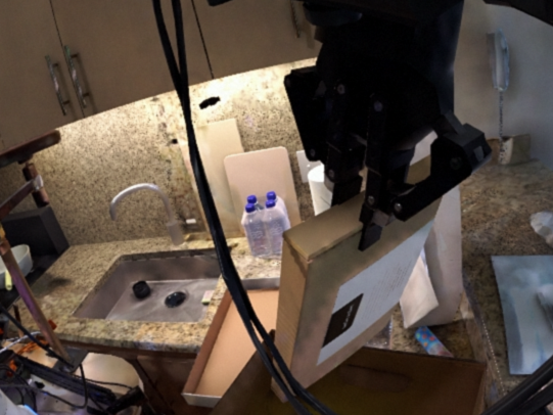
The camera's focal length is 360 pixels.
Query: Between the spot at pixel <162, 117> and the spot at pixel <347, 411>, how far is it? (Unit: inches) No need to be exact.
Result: 42
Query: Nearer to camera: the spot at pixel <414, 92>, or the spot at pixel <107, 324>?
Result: spot at pixel <414, 92>
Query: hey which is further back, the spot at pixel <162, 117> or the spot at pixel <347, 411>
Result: spot at pixel <162, 117>
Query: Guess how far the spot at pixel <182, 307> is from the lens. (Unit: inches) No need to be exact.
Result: 48
